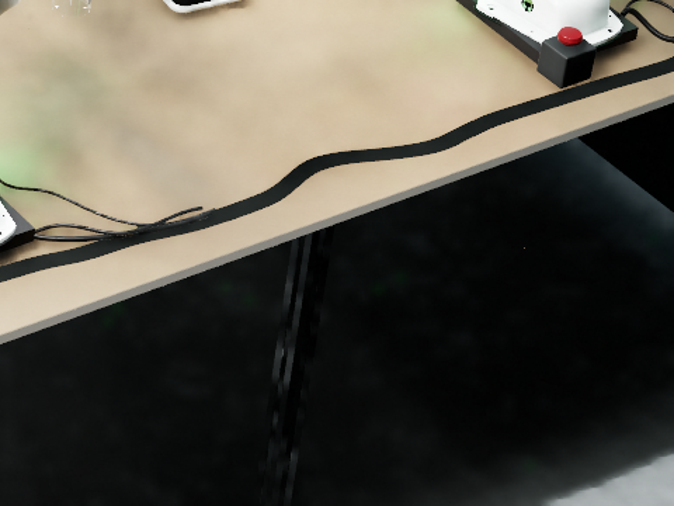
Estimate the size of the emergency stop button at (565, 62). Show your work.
Real size ≈ 8.9 cm
Edge pixels: (560, 88), (573, 26)
Size in pixels = sqrt((573 - 560)^2 + (88 - 26)^2) = 63 px
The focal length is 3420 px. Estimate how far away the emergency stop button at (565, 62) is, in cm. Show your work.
Depth = focal length * real size / size in pixels = 3420 * 8.9 / 63 = 483.1 cm
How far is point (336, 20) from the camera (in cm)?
493.8
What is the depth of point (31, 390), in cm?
537.6
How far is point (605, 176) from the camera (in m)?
6.029
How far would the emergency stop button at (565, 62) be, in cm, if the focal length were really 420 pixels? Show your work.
Depth = focal length * real size / size in pixels = 420 * 8.9 / 63 = 59.3 cm
